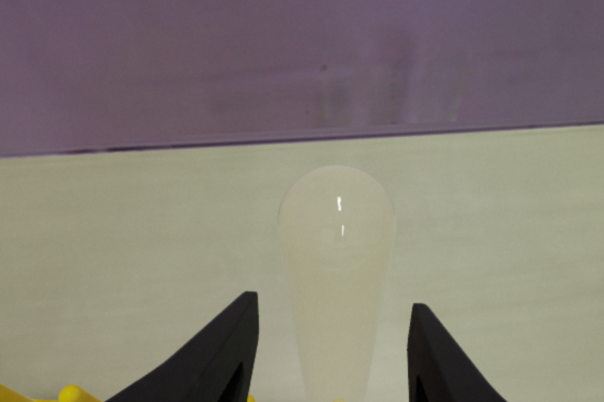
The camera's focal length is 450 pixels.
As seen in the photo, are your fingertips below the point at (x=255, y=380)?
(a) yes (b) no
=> (b)
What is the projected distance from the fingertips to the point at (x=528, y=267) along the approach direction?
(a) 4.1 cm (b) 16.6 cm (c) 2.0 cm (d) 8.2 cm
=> (b)
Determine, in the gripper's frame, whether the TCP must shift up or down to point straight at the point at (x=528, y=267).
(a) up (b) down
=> (b)
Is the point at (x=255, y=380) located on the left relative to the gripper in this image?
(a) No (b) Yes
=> (b)
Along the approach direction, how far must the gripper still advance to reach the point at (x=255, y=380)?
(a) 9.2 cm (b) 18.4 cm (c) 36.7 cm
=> (a)
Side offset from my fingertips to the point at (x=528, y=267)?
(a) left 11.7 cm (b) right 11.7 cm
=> (b)
